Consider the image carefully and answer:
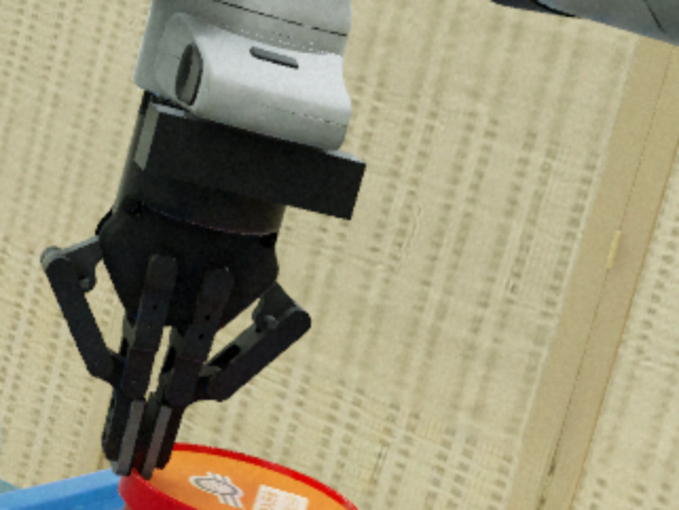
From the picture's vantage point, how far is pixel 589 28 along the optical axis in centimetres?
153.9

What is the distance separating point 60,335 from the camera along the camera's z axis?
1.924 meters

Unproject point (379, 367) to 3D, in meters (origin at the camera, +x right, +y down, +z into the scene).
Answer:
(0.037, 0.102, 1.663)

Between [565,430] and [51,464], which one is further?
[51,464]

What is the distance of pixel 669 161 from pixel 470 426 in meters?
0.299

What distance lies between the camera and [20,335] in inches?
77.34

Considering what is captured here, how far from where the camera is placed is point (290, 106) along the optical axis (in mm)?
741

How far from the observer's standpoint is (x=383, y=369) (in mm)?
1660

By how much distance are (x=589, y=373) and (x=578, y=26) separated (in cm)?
29.3

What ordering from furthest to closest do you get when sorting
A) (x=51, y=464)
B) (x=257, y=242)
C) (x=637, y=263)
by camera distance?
(x=51, y=464)
(x=637, y=263)
(x=257, y=242)

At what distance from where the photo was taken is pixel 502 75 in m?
1.591

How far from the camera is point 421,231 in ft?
5.375

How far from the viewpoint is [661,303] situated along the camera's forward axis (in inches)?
58.13

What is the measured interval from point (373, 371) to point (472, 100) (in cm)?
26.3

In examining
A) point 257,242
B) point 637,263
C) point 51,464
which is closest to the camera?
point 257,242

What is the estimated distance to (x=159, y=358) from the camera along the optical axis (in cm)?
183.1

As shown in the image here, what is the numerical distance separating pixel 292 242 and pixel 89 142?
0.295 metres

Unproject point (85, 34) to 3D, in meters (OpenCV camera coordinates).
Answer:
(-0.262, -0.227, 1.913)

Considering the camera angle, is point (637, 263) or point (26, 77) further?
point (26, 77)

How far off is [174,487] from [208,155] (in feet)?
0.592

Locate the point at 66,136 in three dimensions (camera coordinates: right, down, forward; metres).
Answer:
(-0.285, -0.123, 1.927)

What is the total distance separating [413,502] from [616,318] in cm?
27.0
